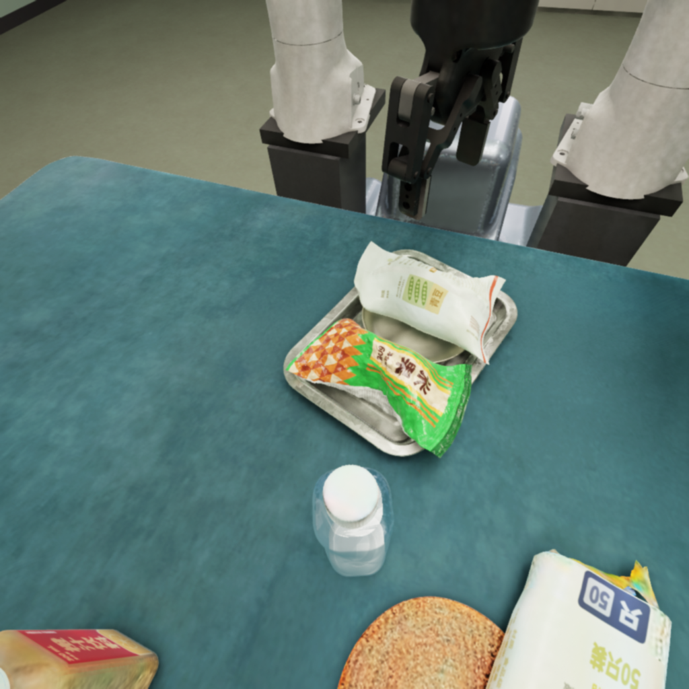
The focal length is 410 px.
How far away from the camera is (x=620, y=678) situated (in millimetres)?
268

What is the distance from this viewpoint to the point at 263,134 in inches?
29.12

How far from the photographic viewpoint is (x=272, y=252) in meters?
0.59

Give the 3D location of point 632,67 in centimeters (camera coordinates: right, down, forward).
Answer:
(35.3, -34.0, 50.5)

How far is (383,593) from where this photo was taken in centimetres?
34.5

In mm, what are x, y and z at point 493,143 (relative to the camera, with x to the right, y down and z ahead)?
(242, -326, 667)

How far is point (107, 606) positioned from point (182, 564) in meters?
0.07

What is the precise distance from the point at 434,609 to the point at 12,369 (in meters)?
0.53

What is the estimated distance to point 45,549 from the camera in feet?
1.23

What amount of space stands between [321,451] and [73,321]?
371 mm

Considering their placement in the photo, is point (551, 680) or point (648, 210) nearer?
point (551, 680)

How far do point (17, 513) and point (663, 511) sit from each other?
603 mm

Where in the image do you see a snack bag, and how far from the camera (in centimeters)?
(438, 391), 38.9 centimeters

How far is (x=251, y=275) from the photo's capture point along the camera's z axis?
0.56 m

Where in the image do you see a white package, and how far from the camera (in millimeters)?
[406, 291], 446 millimeters

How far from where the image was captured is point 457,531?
0.37m

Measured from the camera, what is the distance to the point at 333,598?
345mm

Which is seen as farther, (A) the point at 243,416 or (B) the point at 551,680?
(A) the point at 243,416

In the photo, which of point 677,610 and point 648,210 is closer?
point 677,610
